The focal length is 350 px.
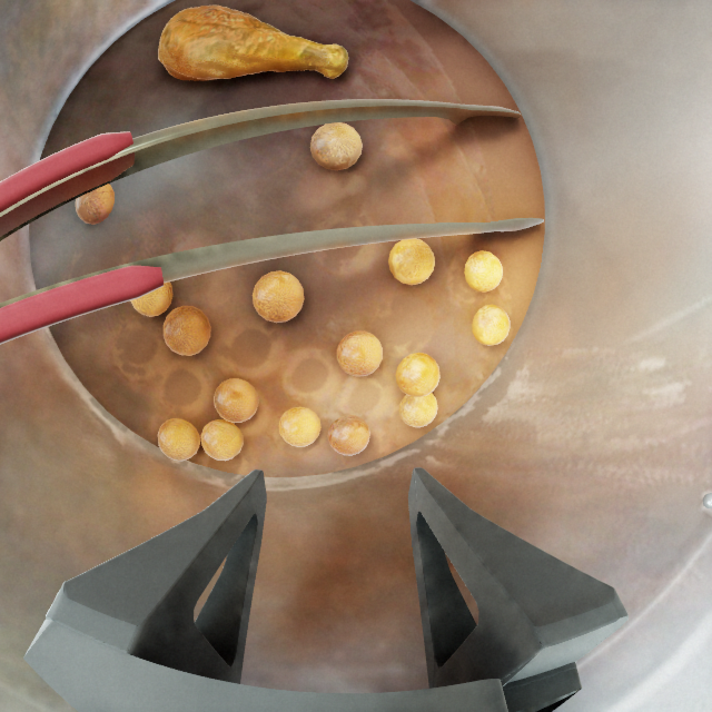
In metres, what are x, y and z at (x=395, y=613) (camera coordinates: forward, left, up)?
(0.119, -0.017, -0.110)

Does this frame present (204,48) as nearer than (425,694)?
No

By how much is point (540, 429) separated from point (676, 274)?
109 mm

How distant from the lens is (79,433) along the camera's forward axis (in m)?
0.147

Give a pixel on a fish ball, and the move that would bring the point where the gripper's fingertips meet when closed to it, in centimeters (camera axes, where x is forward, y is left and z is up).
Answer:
(270, 299), offset (5.6, 3.6, 7.0)

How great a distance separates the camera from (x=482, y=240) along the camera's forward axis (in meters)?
0.192

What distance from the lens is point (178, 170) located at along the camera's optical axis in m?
0.148

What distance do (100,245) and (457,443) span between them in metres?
0.242

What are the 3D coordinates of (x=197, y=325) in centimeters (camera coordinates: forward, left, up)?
(16.5, 8.1, 1.6)

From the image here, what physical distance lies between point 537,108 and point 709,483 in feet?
0.730

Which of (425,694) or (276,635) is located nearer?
(425,694)

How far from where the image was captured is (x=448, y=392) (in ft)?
0.714

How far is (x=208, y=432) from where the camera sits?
185mm

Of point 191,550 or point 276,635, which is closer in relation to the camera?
point 191,550

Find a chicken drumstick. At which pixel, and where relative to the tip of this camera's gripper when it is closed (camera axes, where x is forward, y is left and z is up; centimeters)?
(245, 40), offset (0.6, 4.9, 20.0)

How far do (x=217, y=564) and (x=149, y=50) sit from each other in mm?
246

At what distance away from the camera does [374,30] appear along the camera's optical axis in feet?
0.462

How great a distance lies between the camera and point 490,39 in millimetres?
140

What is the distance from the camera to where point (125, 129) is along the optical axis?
0.133 m
